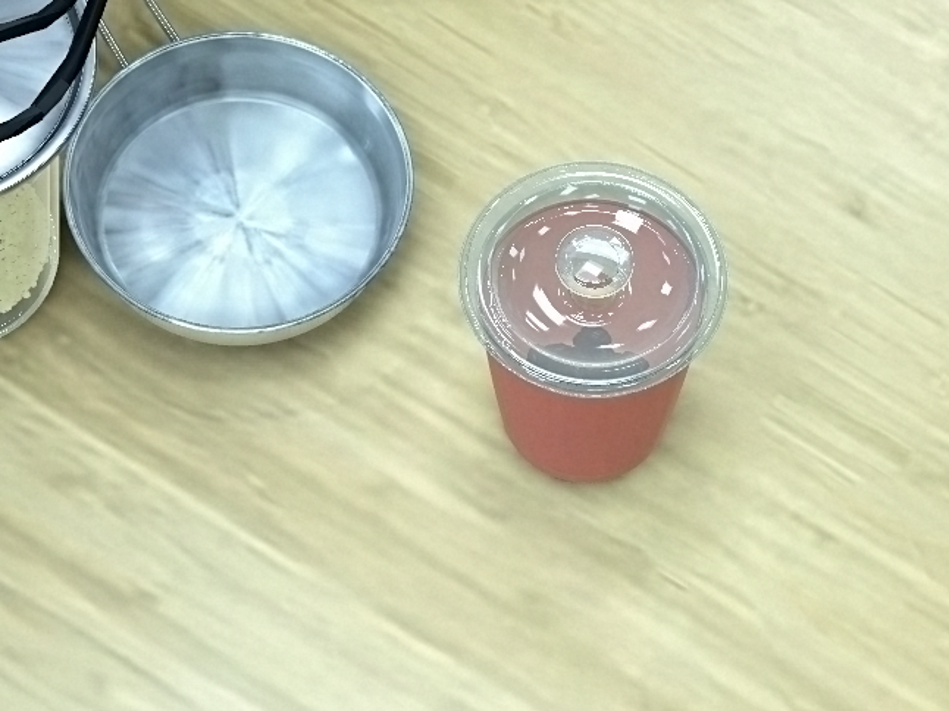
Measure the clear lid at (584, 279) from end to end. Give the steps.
Real size ≈ 8.9 cm
Edges: (458, 279), (728, 279)
Size in pixels = 728 − 458 = 270 px
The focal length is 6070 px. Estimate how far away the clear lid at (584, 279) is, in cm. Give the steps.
Distance from the camera = focal length × real size ÷ size in pixels = 6070 × 8.9 ÷ 270 = 200.1 cm
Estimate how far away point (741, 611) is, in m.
2.059
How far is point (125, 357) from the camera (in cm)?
209.1
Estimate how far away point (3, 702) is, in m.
2.028
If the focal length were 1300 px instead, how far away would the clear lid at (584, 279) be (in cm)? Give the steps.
Distance from the camera = focal length × real size ÷ size in pixels = 1300 × 8.9 ÷ 270 = 42.9 cm
